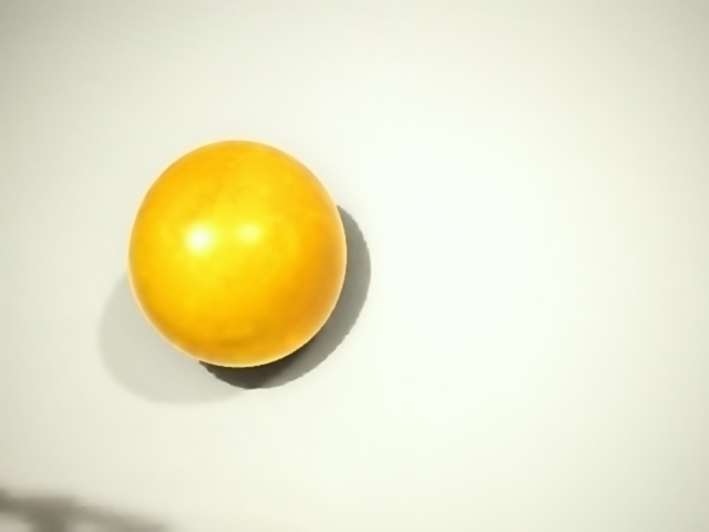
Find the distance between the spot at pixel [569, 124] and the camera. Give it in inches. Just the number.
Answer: 14.3
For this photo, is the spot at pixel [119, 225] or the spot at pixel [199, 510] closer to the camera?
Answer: spot at pixel [199, 510]
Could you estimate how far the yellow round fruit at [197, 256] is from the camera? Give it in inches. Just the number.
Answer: 12.5
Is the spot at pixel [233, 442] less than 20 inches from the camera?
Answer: Yep
